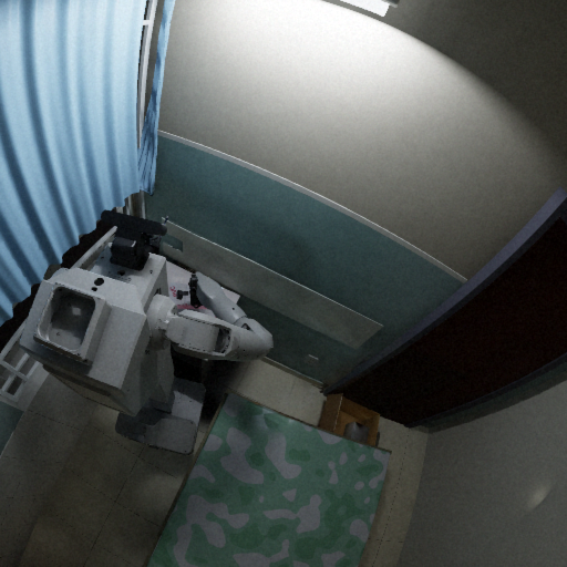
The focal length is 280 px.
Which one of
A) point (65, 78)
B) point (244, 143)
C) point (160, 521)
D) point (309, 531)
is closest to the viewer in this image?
point (65, 78)

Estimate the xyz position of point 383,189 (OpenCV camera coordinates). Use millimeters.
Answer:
(353, -330, 910)

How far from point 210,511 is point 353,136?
1.858 metres

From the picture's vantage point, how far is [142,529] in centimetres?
118.6

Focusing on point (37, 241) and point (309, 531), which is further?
point (309, 531)

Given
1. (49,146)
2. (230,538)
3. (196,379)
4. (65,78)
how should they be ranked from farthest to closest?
(196,379) > (230,538) > (49,146) > (65,78)

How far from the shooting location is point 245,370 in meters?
2.128

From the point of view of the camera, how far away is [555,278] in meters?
0.757

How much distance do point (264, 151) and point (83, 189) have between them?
68.5 centimetres

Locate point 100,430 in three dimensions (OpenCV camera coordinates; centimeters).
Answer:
(-129.8, 103.9, 150.3)

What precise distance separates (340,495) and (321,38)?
2.186 metres

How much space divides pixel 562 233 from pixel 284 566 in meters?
2.078

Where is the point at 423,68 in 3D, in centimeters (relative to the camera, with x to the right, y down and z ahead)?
(40.3, -62.0, 56.9)

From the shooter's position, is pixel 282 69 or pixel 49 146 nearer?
pixel 49 146

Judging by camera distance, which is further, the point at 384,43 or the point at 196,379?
the point at 196,379

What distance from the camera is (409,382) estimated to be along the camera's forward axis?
163.2cm

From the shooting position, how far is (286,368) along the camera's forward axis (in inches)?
85.00

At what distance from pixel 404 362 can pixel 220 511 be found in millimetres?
1352

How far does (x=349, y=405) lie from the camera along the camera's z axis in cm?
200.2

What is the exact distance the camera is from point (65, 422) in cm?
120.4

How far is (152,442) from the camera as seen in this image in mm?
1152

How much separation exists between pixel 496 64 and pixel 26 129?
4.321 feet

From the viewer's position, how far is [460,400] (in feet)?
5.236
